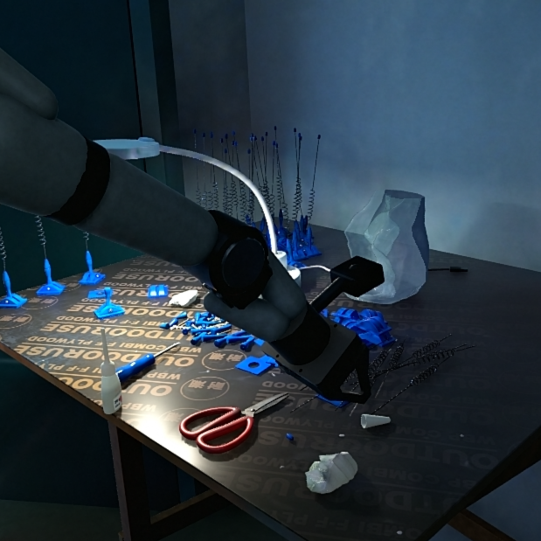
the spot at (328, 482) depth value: 67.5 centimeters
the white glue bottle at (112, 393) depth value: 83.7 centimeters
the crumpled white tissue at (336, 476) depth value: 68.4 centimeters
